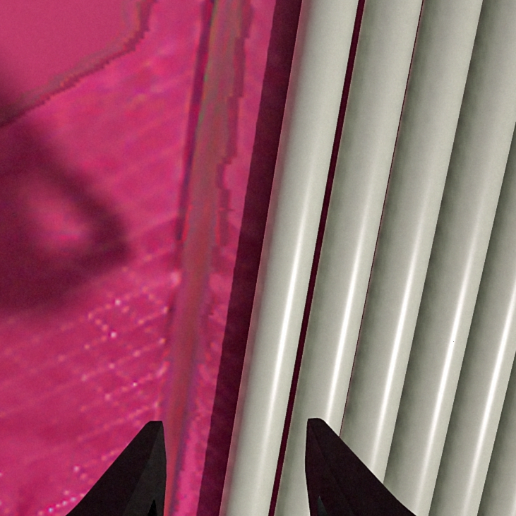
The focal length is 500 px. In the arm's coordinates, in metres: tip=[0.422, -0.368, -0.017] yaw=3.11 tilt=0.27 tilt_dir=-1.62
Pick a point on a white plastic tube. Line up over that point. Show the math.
White plastic tube: pixel (322, 49)
Going straight down, the gripper lands at: (231, 331)
Error right in the image ≈ 0.029 m
Error up in the image ≈ 0.094 m
Image right, in the arm's axes = (cos(yaw), sin(yaw)) = (cos(3.11), sin(3.11)) = (-1.000, 0.032)
Image up, in the arm's axes = (-sin(yaw), cos(yaw)) = (-0.032, -1.000)
Move = error right × image right + error up × image up = 0.029 × (-1.000, 0.032) + 0.094 × (-0.032, -1.000) = (-0.032, -0.093) m
Target = tip + move = (0.422, -0.368) + (-0.032, -0.093) = (0.390, -0.461) m
Distance to move = √((-0.032)² + (-0.093)²) = 0.098 m
Lined up already (within 0.02 m)? 0.098 ≥ 0.02, so no
